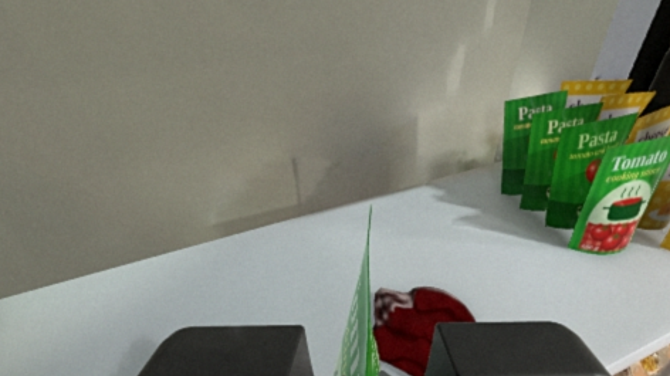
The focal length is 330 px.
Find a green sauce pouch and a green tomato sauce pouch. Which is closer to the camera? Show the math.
Green sauce pouch: pixel (611, 233), depth: about 40.0 cm
Green tomato sauce pouch: pixel (349, 359), depth: about 12.6 cm
Comparison: 12.6 < 40.0
Closer: green tomato sauce pouch
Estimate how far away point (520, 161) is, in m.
0.503
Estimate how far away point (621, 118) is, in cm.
40.5
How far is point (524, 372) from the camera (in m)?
0.040
